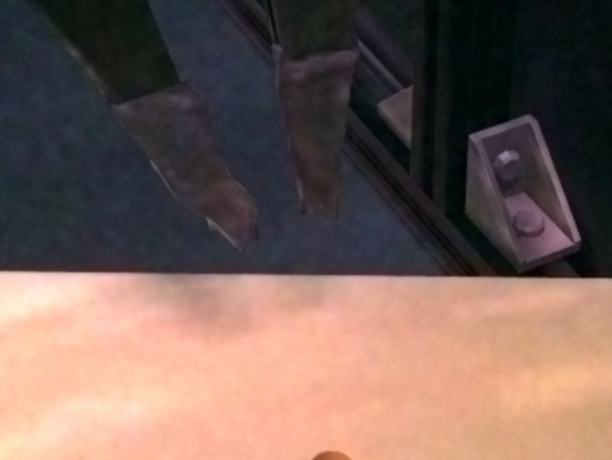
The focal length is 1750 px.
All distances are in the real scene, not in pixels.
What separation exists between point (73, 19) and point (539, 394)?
0.108 m

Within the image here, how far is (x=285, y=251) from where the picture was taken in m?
0.505

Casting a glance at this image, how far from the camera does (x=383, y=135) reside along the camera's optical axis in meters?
0.514

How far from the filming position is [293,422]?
30.8 cm

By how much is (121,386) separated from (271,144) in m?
0.234

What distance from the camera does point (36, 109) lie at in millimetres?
557

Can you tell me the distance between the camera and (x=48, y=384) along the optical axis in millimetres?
316

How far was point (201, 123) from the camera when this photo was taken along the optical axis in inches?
11.04

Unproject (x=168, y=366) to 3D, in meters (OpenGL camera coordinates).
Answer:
(-0.025, -0.025, -0.319)

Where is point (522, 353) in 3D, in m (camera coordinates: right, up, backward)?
(0.039, -0.022, -0.320)

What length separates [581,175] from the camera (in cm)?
45.8

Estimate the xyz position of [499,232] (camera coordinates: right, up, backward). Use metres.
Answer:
(0.051, -0.001, -0.468)

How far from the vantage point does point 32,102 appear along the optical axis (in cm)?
56.0

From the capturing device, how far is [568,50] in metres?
0.443

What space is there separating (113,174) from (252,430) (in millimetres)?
237
